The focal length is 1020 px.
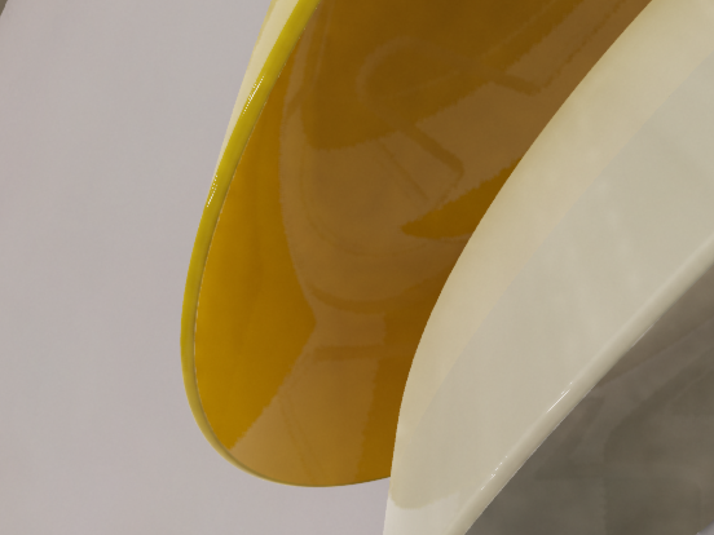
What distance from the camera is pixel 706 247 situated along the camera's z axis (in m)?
0.071

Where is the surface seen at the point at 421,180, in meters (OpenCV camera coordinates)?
(0.012, -0.016, 0.193)

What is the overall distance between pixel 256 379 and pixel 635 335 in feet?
0.327

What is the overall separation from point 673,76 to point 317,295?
11.1cm

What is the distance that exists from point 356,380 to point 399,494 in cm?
9.0

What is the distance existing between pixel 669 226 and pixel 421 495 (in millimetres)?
40

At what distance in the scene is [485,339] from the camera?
0.096 m

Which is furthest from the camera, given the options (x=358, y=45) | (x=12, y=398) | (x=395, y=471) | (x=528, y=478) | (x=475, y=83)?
(x=12, y=398)

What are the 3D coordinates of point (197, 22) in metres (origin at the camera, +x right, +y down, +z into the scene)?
(-0.058, -0.089, 0.372)

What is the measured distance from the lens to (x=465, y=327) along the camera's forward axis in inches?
4.07

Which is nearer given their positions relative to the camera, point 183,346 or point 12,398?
point 183,346

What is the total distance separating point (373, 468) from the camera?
205 millimetres

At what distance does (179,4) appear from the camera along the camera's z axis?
0.377 m

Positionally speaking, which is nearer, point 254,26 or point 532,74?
point 532,74

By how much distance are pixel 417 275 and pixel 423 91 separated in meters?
0.055

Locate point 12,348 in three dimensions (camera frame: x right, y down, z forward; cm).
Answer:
(-14.0, 3.3, 41.2)

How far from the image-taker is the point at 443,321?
0.369 feet

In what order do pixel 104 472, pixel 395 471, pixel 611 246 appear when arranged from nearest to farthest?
pixel 611 246 → pixel 395 471 → pixel 104 472

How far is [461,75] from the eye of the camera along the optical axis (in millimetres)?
174

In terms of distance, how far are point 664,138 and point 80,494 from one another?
1.138 feet

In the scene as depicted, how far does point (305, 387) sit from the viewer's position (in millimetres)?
186

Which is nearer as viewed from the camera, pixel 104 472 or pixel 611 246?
pixel 611 246

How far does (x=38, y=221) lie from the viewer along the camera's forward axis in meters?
0.409
